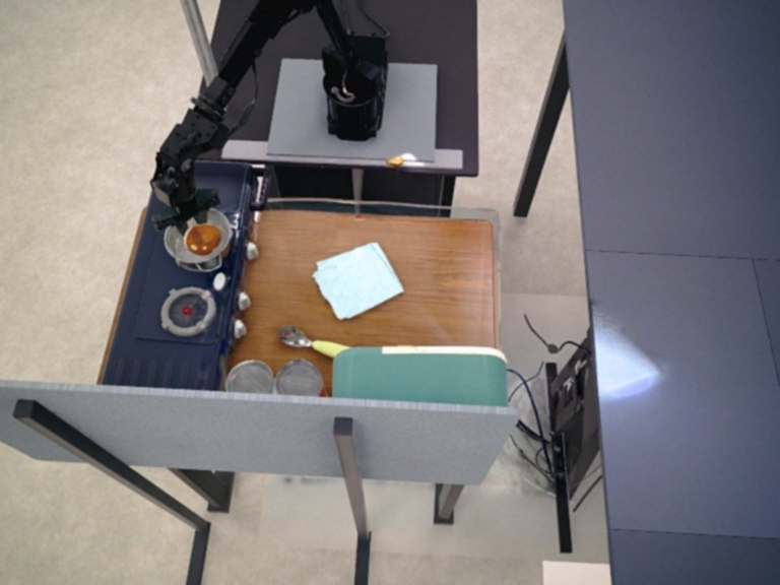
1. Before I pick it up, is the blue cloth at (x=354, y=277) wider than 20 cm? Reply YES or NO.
NO
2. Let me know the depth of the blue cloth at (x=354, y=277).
Roughly 110.6 cm.
